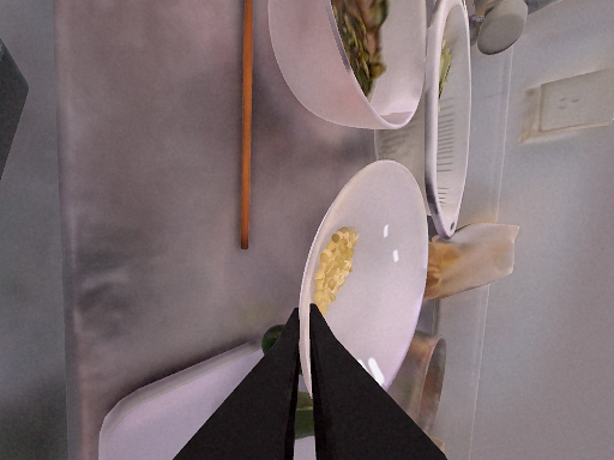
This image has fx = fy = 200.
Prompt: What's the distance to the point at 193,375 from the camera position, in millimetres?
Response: about 148 mm

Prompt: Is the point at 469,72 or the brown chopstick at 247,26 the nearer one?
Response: the brown chopstick at 247,26

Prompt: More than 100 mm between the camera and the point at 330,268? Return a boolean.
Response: true

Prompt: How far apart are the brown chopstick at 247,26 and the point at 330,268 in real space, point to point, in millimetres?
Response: about 205 mm

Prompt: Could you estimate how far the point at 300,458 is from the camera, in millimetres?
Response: about 241 mm

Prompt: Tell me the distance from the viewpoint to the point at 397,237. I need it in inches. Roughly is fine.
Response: about 8 in

